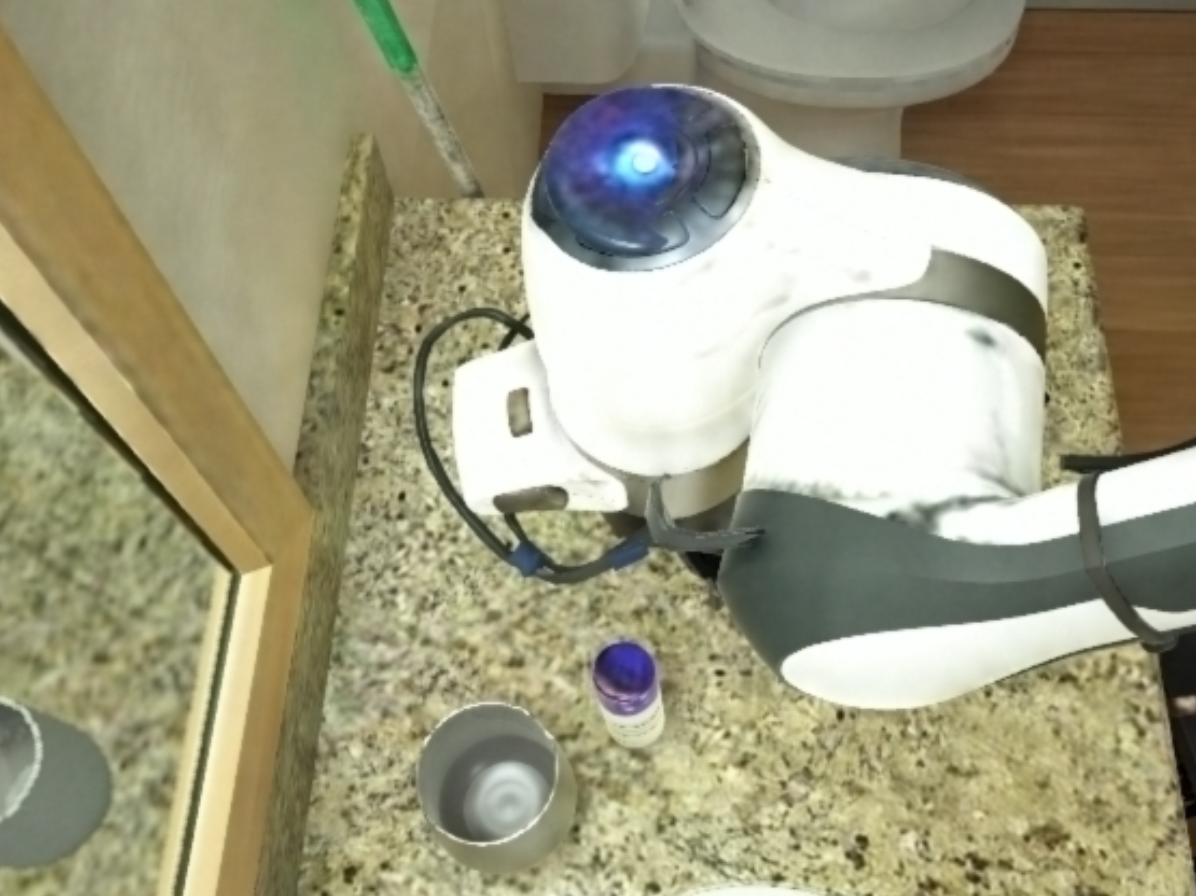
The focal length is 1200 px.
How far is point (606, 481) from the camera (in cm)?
46.8
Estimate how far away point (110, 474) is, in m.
0.518
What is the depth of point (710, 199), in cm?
34.6
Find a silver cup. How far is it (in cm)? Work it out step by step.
Position in the image: (518, 772)
Edge pixels: (457, 710), (534, 865)
Size in the image = sqrt((534 - 457)^2 + (865 - 710)^2) = 173 px
True size: about 10.3 cm
Depth = focal length * true size / size in the image = 1200 * 10.3 / 173 = 71.4 cm
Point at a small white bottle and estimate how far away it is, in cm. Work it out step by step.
Position in the image: (641, 729)
Edge pixels: (607, 727), (663, 715)
Size in the image = sqrt((663 - 607)^2 + (727 - 715)^2) = 57 px
True size: about 3.6 cm
Depth = focal length * true size / size in the image = 1200 * 3.6 / 57 = 75.8 cm
